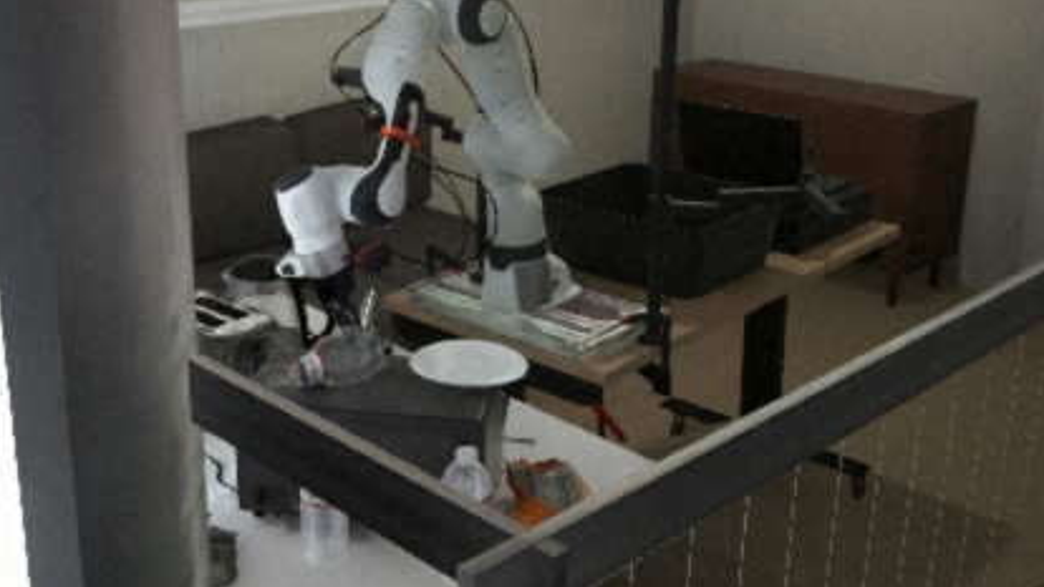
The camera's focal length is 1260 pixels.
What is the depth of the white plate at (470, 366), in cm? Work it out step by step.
Actual size ≈ 17.0 cm
Opposite edges: (411, 364), (526, 364)
Apparent size = 526 - 411 = 115 px
Distance from the camera = focal length × actual size / apparent size = 1260 × 17.0 / 115 = 186.3 cm
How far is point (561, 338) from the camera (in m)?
2.419
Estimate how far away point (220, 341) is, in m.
2.048
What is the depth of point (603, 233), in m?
2.784
